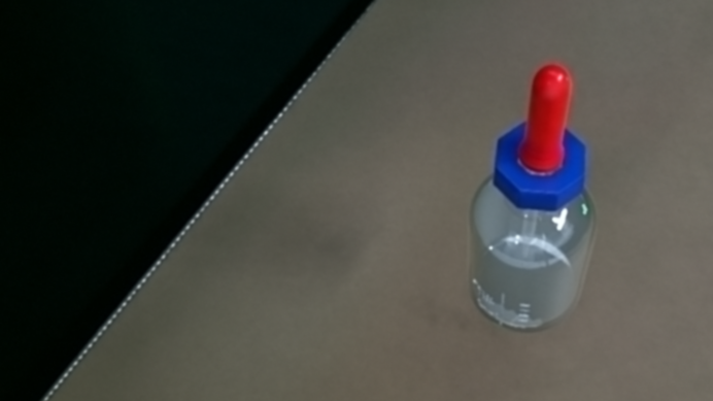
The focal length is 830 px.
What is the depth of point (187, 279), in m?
0.418
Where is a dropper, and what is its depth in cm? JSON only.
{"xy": [549, 121], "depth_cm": 29.1}
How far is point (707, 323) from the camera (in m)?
0.388
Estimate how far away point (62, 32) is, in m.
0.361
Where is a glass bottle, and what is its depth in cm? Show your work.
Location: (546, 273)
Opposite edges: (468, 212), (593, 243)
Apparent size = √((593 − 468)² + (243 − 212)²) = 129 px
Actual size ≈ 5.3 cm
Depth = focal length × actual size ÷ apparent size = 830 × 5.3 ÷ 129 = 34.1 cm
